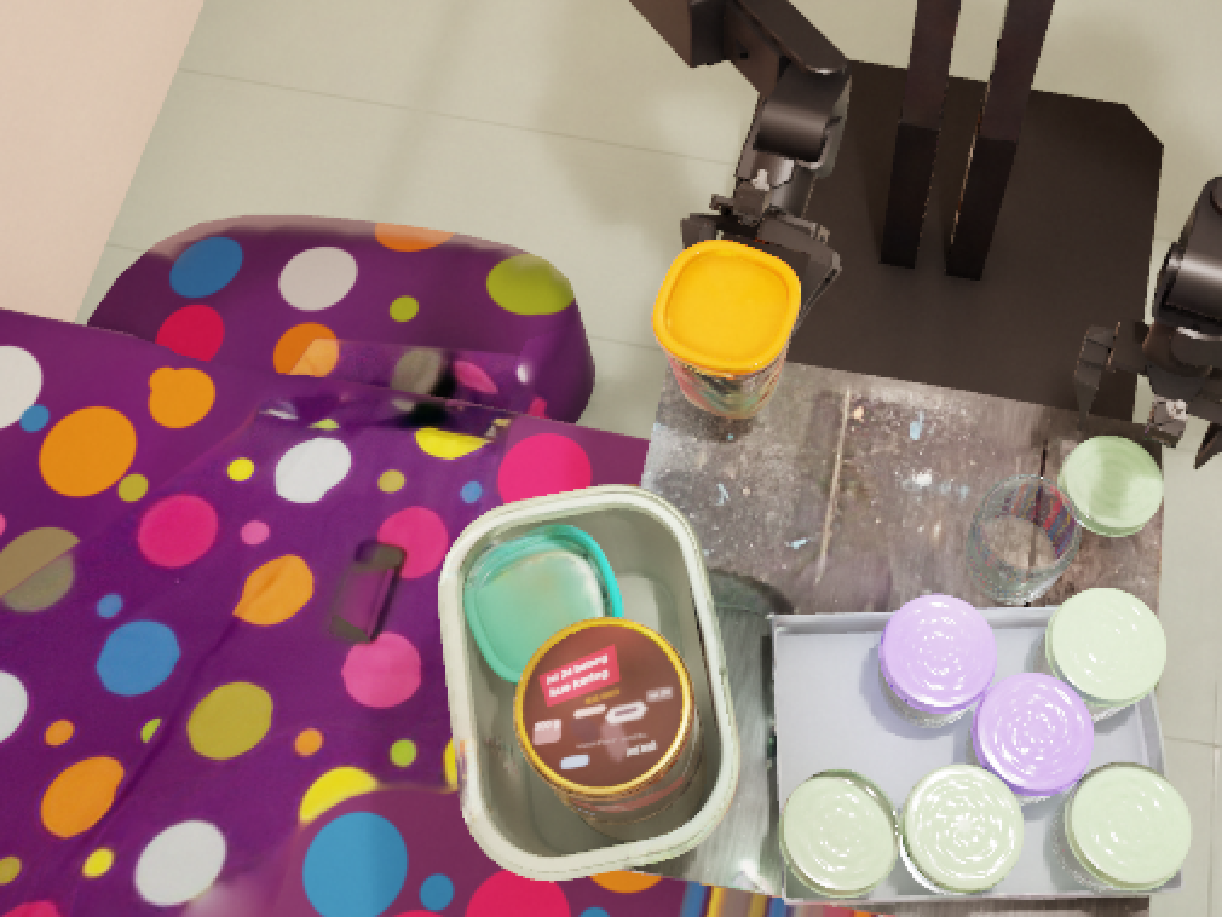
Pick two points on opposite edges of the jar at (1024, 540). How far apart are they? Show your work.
True span ≈ 8.9 cm
Edge pixels: (973, 515), (1069, 563)
Apparent span = √((1069 - 973)² + (563 - 515)²) = 107 px
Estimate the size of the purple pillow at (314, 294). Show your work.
True span ≈ 68.4 cm
Edge pixels: (130, 263), (587, 340)
Apparent span = √((587 - 130)² + (340 - 263)²) = 463 px
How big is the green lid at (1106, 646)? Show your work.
True span ≈ 9.7 cm
Edge pixels: (1062, 602), (1151, 691)
Apparent span = √((1151 - 1062)² + (691 - 602)²) = 126 px
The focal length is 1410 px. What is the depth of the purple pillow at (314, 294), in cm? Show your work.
Distance from the camera = focal length × true span / apparent span = 1410 × 68.4 / 463 = 208.3 cm
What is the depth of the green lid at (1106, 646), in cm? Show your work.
Distance from the camera = focal length × true span / apparent span = 1410 × 9.7 / 126 = 108.5 cm
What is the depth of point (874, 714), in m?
1.25
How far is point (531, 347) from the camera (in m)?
1.97
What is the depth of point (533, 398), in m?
2.01
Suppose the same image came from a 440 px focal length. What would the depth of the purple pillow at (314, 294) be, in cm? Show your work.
Distance from the camera = focal length × true span / apparent span = 440 × 68.4 / 463 = 65.0 cm
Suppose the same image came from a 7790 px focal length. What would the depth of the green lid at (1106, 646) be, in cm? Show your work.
Distance from the camera = focal length × true span / apparent span = 7790 × 9.7 / 126 = 599.7 cm
